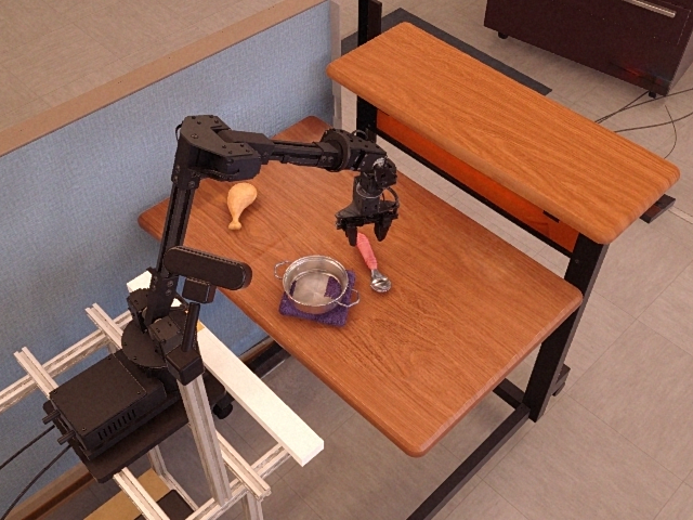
The point at <631, 280> or the purple cloth at pixel <285, 308>: which one is farther away from the camera?
The point at <631, 280> is farther.
Find the distance between the chicken leg at pixel <238, 200> and the camera.
It's 1.30 meters away.
How far does the camera sit from the silver pot at pixel <308, 295>?
The silver pot at pixel <308, 295> sits about 1.18 meters away.
I want to know how far the red handled spoon at pixel <368, 255> is from the camera.
Close to 1.24 meters.
How far does the camera sit from the point at <485, 334>?
About 1.16 meters from the camera.
Determine whether the point at <334, 401> or the point at <77, 92> is closer to the camera.
The point at <334, 401> sits closer.
Quick one: depth of the point at <328, 302>?
Roughly 1.14 meters.
Looking at this photo, what's the depth of the point at <324, 1>?
Its depth is about 1.35 meters.
